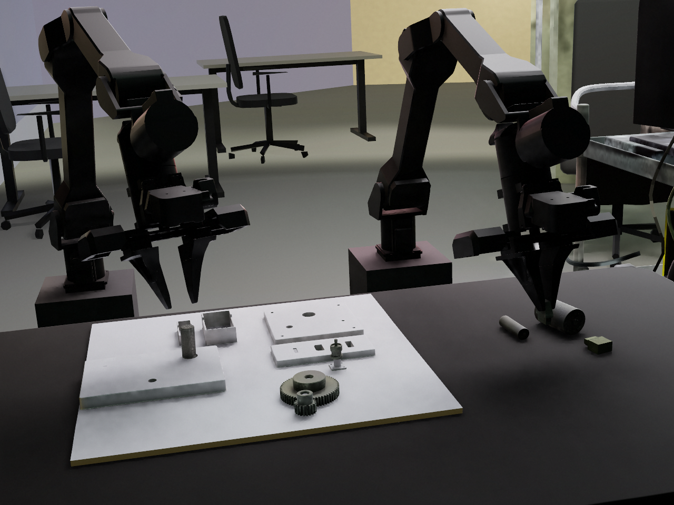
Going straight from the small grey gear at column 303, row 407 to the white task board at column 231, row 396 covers 0.10 m.
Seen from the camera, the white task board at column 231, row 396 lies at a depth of 0.95 m.
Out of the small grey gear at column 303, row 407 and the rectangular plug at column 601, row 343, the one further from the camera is the rectangular plug.
